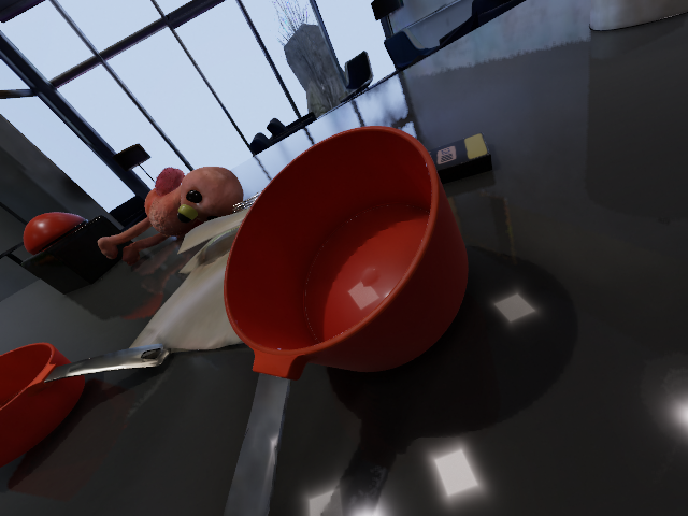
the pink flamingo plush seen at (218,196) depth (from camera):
355 millimetres
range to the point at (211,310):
192 millimetres
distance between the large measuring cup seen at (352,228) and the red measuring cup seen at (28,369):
270 millimetres
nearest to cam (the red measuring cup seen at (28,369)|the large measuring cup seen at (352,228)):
The large measuring cup
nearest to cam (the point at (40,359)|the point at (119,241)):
The point at (40,359)
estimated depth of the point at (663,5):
232 millimetres
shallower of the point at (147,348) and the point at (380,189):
The point at (380,189)
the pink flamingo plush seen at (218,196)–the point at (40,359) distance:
224 millimetres
